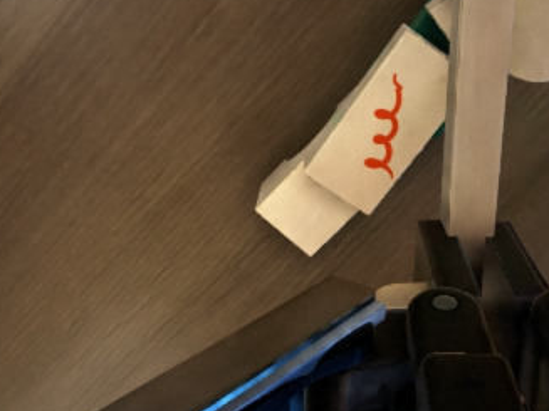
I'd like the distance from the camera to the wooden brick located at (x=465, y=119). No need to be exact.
14 centimetres
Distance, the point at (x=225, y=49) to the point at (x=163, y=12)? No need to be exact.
3 centimetres
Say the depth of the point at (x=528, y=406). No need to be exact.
13 centimetres
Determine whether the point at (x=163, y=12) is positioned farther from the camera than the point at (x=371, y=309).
yes
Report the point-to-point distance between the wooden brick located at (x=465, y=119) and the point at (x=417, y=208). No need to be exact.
17 centimetres
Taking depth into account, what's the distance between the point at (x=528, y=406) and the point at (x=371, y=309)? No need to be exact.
4 centimetres
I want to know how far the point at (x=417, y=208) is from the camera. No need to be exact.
31 centimetres
